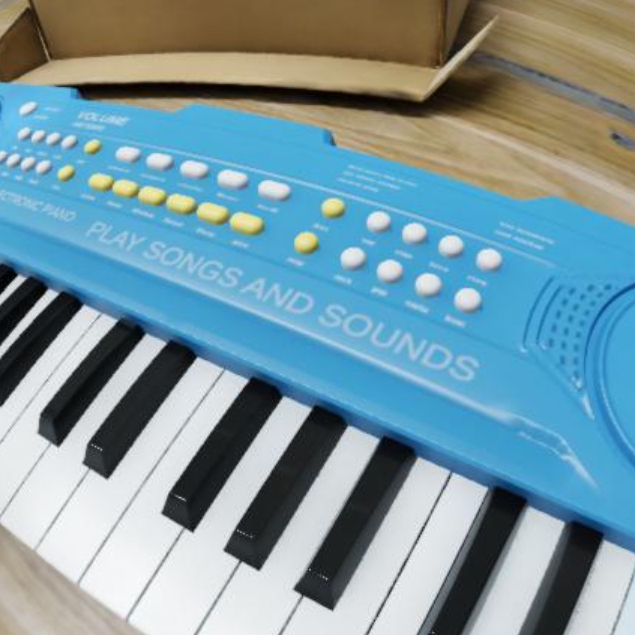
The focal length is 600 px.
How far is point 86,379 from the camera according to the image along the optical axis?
6.13 inches

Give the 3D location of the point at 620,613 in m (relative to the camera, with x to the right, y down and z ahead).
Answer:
(0.066, 0.062, 0.106)

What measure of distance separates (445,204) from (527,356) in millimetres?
55

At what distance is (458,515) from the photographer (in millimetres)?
125

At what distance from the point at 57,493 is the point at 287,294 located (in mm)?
80

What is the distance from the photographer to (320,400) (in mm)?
141

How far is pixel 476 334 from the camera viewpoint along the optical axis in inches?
5.61

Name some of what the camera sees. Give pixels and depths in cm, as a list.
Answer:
- blue keyboard [589, 458]: 12.0 cm

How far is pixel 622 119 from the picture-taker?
0.960ft

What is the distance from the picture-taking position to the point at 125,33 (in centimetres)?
35.7

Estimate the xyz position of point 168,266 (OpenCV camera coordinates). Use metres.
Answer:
(-0.043, -0.016, 0.171)

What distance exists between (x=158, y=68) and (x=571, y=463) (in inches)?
12.60

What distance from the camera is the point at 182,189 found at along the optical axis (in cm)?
19.0

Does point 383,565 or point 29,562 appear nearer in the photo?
point 383,565

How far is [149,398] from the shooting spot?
0.150 metres

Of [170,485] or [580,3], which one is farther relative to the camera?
[580,3]

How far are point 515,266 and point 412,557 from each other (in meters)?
0.080

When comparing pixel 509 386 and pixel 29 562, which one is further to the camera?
pixel 29 562
